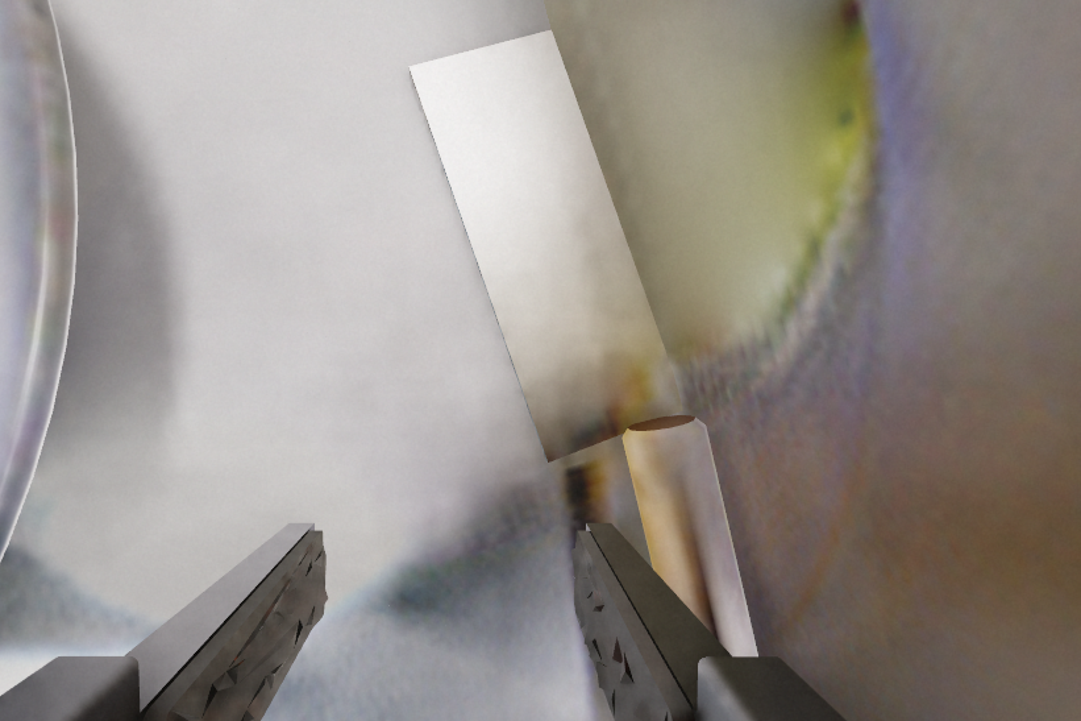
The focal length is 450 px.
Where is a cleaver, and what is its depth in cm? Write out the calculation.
Position in the image: (527, 247)
Edges: (520, 385), (658, 331)
Size in the image = √((658 − 520)² + (385 − 331)²) = 148 px
True size ≈ 5.5 cm
Depth = focal length × true size ÷ size in the image = 450 × 5.5 ÷ 148 = 16.7 cm
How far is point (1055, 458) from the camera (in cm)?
7.5
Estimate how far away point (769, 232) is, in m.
0.12
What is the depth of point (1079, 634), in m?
0.08
